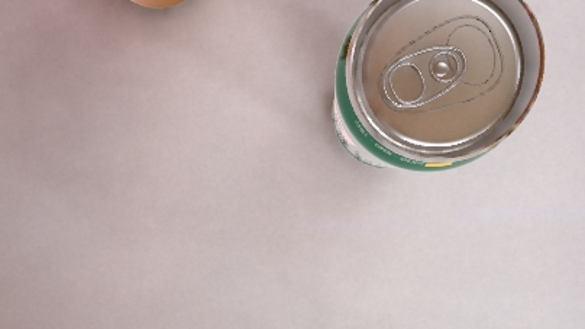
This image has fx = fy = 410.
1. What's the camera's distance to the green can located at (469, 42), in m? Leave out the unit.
0.116
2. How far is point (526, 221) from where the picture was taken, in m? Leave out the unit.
0.210
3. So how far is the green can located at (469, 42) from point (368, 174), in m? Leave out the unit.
0.107
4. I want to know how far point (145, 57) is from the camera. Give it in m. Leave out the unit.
0.225
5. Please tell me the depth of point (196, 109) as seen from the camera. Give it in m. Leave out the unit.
0.223
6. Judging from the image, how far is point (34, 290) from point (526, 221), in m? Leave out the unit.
0.274
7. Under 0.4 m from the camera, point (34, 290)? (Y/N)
Y
